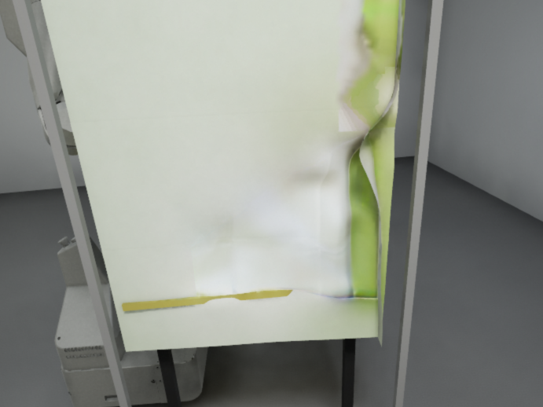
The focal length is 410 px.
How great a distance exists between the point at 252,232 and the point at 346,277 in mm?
257

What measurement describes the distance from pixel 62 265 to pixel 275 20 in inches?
49.08

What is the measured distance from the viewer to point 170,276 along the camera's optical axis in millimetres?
993

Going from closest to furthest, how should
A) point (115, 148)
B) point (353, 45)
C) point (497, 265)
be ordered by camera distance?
point (353, 45) → point (115, 148) → point (497, 265)

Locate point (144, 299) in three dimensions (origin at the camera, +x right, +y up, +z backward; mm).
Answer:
(-312, -238, -1007)

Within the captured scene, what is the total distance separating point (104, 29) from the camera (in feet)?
2.555

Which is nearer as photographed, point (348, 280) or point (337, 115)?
point (337, 115)

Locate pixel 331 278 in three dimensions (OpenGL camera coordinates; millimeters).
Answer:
(147, -185, -997)

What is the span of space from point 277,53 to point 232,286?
0.556m

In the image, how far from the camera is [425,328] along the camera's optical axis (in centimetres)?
195.9

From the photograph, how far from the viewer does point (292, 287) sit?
3.339ft

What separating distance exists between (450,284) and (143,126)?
2030 mm

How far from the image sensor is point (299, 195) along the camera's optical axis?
937 mm

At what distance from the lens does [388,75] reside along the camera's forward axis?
81.6 centimetres

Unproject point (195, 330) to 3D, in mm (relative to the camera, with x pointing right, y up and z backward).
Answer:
(-195, -326, -1042)

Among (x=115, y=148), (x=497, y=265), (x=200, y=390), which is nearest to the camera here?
(x=115, y=148)

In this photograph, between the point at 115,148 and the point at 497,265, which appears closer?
the point at 115,148

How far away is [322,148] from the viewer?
86.6 centimetres

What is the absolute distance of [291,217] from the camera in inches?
37.53

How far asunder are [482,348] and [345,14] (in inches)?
65.32

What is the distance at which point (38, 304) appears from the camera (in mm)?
2324

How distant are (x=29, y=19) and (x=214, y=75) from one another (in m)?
0.327
